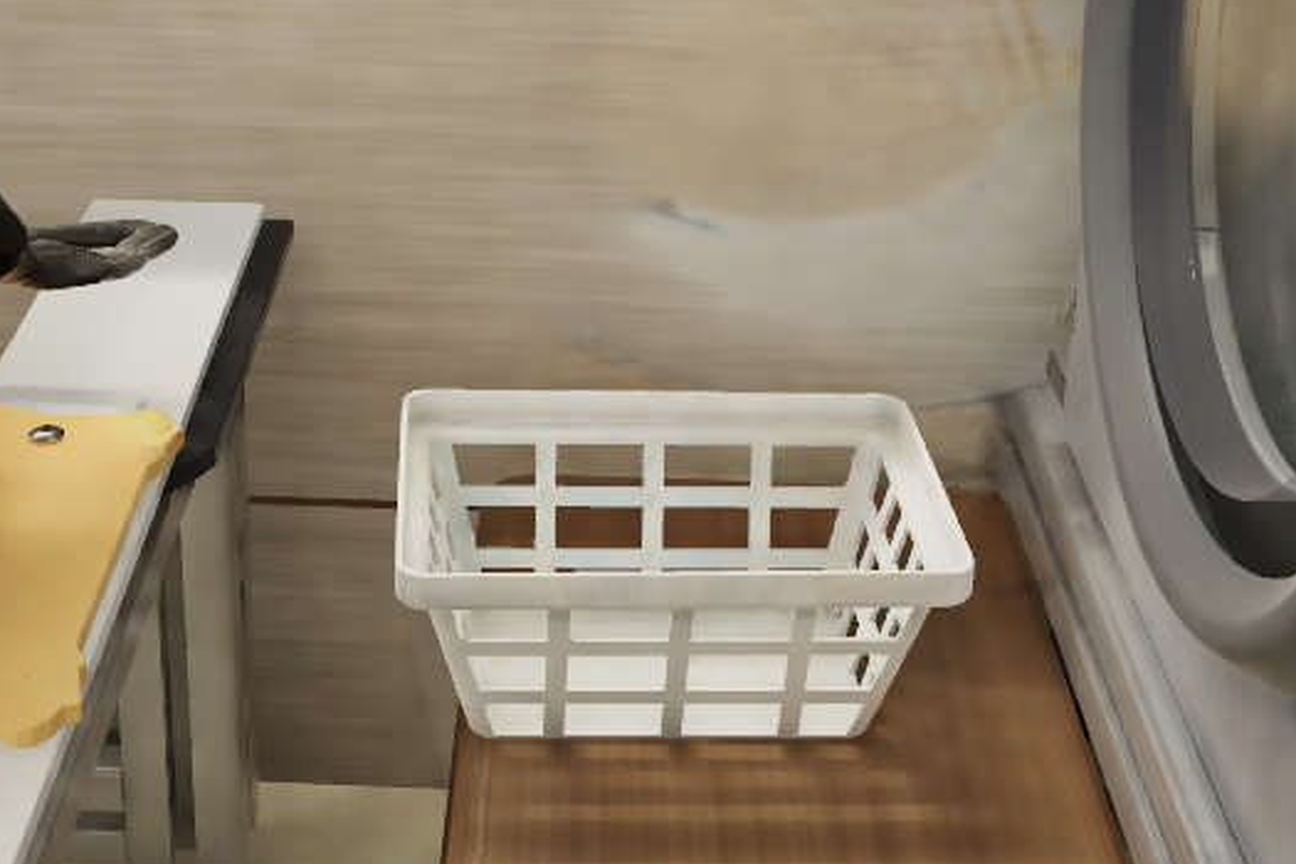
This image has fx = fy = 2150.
From this vantage point, how far off is the washing machine door at pixel (1287, 440)? 453 mm
Whats the length of the white basket at pixel (754, 630) 152 mm
Measure the width of the white basket at pixel (754, 630) from the image. 102 mm
distance camera the white basket at pixel (754, 630) 633 mm
